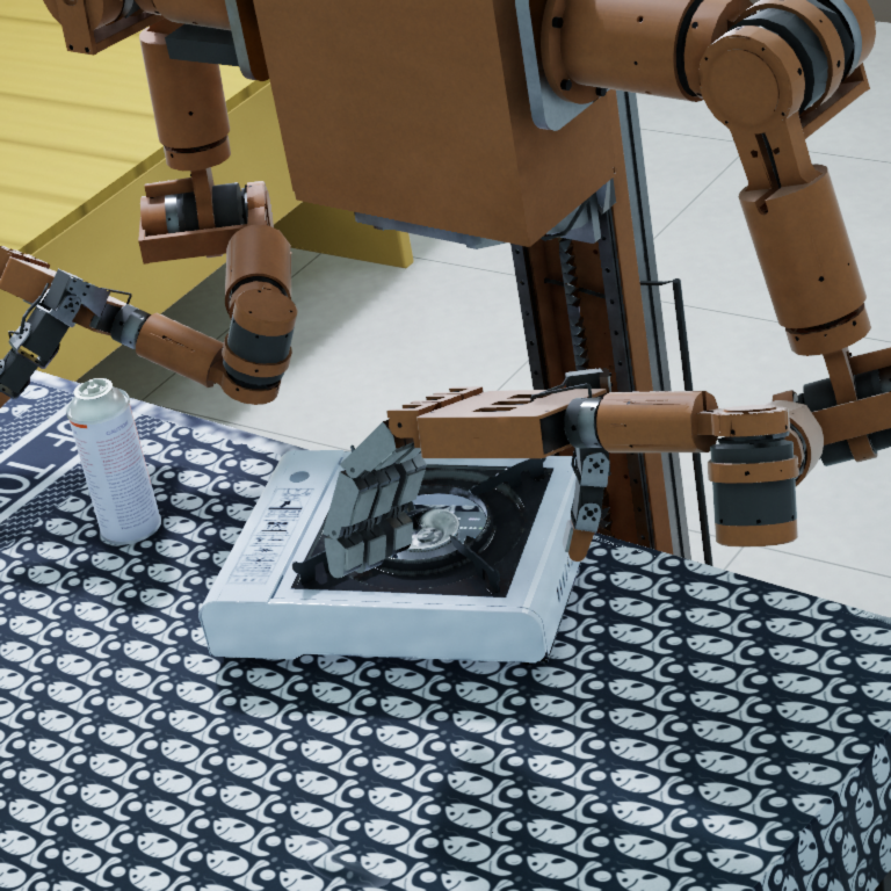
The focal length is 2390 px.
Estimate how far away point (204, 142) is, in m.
2.670
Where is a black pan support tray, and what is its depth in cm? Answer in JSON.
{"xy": [509, 531], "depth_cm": 230.2}
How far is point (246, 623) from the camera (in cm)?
227.1
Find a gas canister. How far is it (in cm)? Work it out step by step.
Pixel: (104, 434)
Endpoints: (83, 469), (142, 453)
Size in the image = √((142 − 83)² + (469 − 453)²) = 61 px
True size ≈ 6.3 cm
Distance from the camera = focal length × true size / size in the image = 2390 × 6.3 / 61 = 246.8 cm
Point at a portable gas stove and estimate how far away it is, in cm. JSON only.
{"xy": [263, 570], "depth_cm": 229.4}
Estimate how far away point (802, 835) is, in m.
1.997
